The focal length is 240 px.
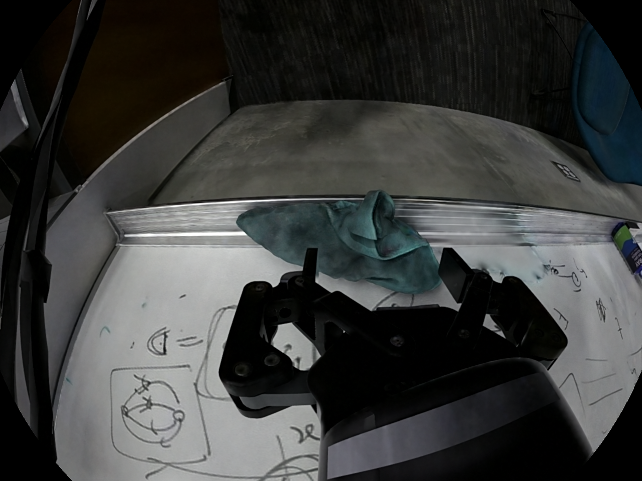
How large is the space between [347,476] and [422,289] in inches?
9.94

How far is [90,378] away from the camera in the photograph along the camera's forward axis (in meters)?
0.178

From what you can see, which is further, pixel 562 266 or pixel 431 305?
pixel 562 266

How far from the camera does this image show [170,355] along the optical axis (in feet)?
0.722

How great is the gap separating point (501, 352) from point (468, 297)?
0.096 ft

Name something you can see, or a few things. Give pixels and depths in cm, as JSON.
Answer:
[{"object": "teal cloth", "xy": [386, 256], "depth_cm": 23.9}]

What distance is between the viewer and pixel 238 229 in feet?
1.121

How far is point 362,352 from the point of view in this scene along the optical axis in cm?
7.4

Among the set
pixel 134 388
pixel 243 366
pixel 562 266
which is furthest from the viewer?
pixel 562 266

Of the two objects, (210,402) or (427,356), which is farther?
(210,402)

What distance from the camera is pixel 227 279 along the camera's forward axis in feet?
0.965

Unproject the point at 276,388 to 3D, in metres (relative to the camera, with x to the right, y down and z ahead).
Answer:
(-0.015, 0.049, 0.067)

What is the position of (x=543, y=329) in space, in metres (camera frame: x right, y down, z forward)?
(0.096, 0.038, 0.066)

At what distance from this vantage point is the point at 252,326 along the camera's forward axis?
0.083m

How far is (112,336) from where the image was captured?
0.745 ft

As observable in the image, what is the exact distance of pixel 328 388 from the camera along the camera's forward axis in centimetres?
6.1

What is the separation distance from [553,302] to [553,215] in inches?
6.29

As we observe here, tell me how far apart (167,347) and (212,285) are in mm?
102
